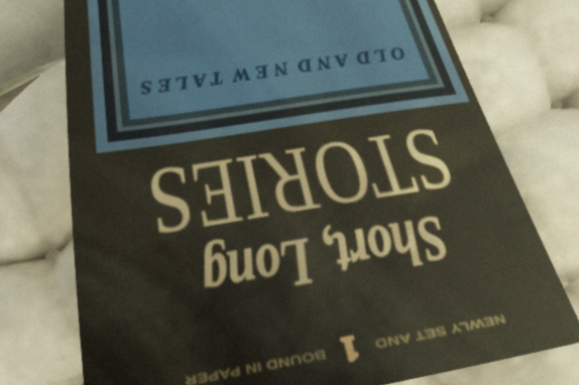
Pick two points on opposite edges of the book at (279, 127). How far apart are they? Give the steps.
Actual size ≈ 14.6 cm
Endpoints: (69, 168), (473, 90)
Apparent size = sqrt((473 - 69)^2 + (168 - 90)^2) = 411 px
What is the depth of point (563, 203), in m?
0.158
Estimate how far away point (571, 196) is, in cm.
15.8
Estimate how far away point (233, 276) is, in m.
0.110
